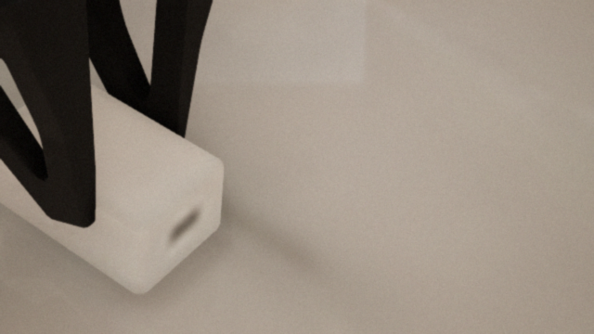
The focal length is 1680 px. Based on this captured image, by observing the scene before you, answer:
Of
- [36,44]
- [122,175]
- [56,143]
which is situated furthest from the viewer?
[122,175]

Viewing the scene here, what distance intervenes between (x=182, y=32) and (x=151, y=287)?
2.48 inches

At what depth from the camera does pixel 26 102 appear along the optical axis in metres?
0.373

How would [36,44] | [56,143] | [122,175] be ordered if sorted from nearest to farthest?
1. [36,44]
2. [56,143]
3. [122,175]

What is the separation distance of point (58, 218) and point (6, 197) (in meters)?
0.024

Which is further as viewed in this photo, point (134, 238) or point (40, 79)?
point (134, 238)

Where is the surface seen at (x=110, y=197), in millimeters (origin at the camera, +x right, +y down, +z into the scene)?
(-45, 7, 403)

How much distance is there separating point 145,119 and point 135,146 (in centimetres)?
1.1

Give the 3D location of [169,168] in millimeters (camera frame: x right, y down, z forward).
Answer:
(-31, 0, 412)

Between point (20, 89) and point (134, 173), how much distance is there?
5.0cm

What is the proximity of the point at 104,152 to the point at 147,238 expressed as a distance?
2.9cm

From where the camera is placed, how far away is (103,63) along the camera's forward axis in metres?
0.428

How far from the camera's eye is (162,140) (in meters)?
0.419

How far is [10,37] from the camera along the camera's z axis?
34.8 cm

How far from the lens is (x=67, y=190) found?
395 millimetres

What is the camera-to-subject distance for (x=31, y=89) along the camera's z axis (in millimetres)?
365

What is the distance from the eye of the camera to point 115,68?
42.6 cm

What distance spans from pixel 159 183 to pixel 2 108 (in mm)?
42

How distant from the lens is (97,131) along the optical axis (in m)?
0.420

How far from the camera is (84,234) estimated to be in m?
0.411

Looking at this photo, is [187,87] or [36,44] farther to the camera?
[187,87]

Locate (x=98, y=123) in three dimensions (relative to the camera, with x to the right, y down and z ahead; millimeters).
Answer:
(-50, -11, 422)

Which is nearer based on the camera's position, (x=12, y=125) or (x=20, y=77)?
(x=20, y=77)
